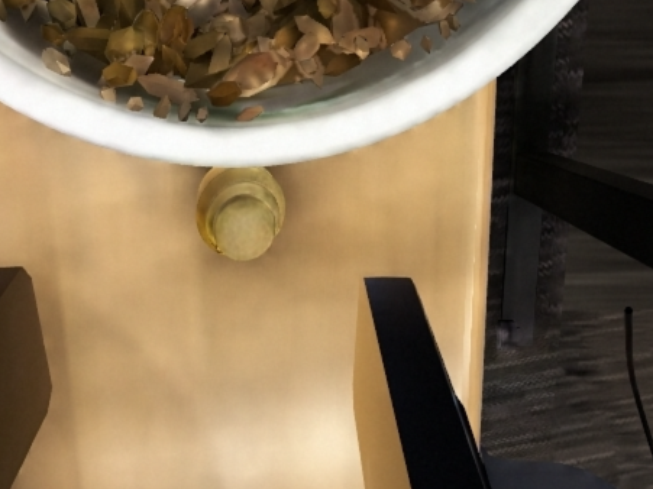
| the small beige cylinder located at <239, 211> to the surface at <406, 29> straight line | 0.037 m |
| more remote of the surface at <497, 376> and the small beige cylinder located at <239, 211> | The surface at <497, 376> |
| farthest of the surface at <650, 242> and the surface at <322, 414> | The surface at <650, 242> |
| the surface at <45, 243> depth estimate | 0.119 m |
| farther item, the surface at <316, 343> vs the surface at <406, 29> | The surface at <316, 343> |
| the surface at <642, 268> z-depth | 1.188 m |
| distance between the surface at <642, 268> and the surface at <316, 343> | 1.193 m |
